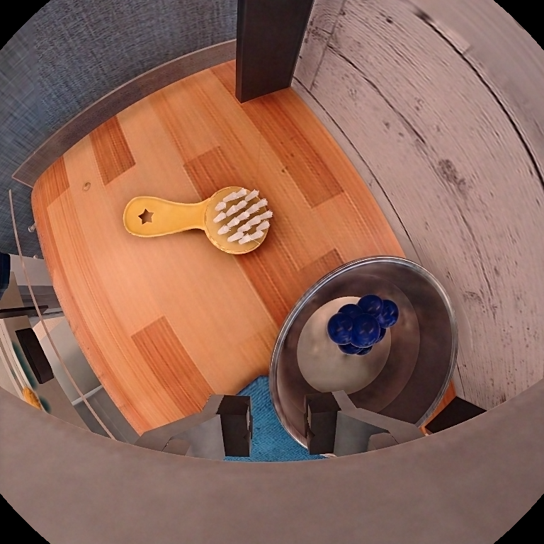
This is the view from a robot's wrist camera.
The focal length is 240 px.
Question: Tell me if the surface at x=150, y=361 is nearer to the camera than 6 centimeters.
Answer: nope

Question: Give the 3D distance separating the surface at x=387, y=478 and the yellow scrubber @ x=236, y=214. [cm]
Answer: about 13.4 centimeters

Question: Of the surface at x=380, y=346 and the yellow scrubber @ x=236, y=214, which sits deeper in the scene?
Answer: the surface at x=380, y=346

Question: Quick one: the surface at x=144, y=220 or the blue toy grapes @ x=342, y=326, which is farther out from the camera?
Answer: the surface at x=144, y=220

Question: Next, the distance between the blue toy grapes @ x=342, y=326 and the surface at x=51, y=202. [cm]
Answer: about 23.7 centimeters

Question: The surface at x=95, y=200 from the surface at x=488, y=263, distance? [cm]
Answer: about 25.5 centimeters

